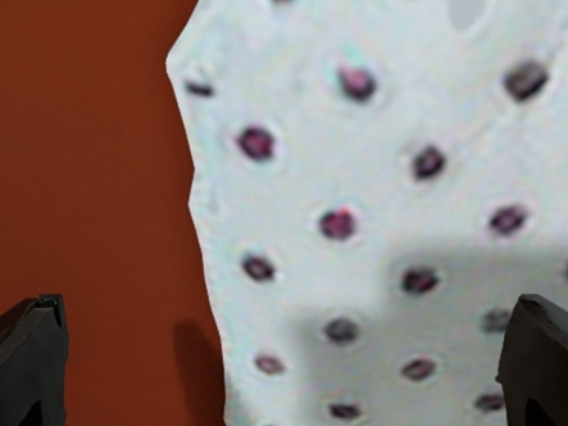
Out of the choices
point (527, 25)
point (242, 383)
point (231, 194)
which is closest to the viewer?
point (527, 25)

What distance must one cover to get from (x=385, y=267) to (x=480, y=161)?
0.028 meters

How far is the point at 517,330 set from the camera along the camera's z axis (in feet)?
0.306

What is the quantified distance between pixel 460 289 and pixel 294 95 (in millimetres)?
54

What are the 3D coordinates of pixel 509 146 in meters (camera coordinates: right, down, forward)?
(0.039, -0.012, 0.122)

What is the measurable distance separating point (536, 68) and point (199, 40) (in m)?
0.056

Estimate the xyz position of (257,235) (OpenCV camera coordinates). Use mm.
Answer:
(-5, 4, 136)

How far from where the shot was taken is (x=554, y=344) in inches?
3.21

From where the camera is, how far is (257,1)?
111 mm

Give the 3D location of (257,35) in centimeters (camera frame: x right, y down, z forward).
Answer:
(-0.4, -3.0, 11.3)

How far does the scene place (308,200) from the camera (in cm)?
12.9

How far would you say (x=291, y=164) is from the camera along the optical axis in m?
0.125

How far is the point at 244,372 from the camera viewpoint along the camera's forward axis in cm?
16.0

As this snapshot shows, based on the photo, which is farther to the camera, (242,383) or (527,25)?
(242,383)

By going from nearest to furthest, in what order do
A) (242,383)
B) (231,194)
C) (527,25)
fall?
(527,25) < (231,194) < (242,383)

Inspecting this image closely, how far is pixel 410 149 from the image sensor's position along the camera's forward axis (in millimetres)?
122

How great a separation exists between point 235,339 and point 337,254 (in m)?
0.034

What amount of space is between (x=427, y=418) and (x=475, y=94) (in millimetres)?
81

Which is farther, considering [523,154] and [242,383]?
[242,383]

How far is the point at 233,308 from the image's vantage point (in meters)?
0.149

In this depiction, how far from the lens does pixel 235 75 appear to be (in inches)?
4.61

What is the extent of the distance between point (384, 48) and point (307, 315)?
0.194 ft
